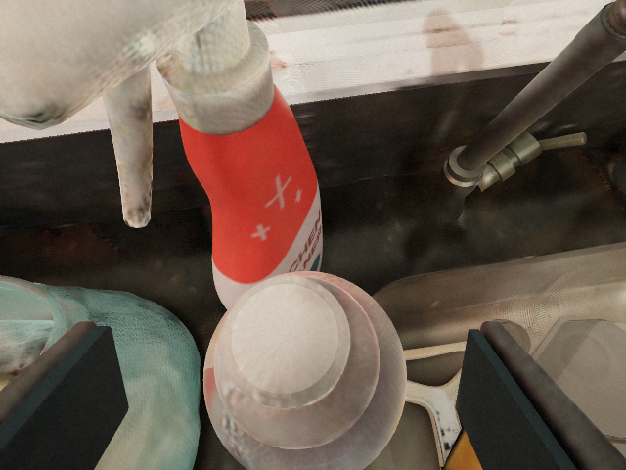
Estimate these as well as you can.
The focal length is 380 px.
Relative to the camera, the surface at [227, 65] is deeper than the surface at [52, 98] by 4 cm.
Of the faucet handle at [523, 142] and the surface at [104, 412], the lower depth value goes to the surface at [104, 412].
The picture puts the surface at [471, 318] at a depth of 46 cm.
